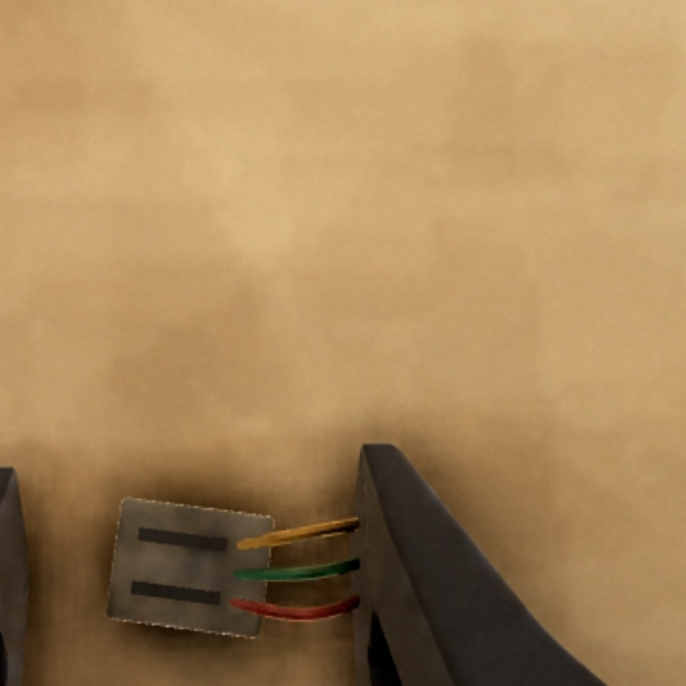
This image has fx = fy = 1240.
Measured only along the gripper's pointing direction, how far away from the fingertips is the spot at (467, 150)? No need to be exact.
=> About 3 cm
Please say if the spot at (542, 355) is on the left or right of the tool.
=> Right
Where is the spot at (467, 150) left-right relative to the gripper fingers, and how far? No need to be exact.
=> Right by 3 cm
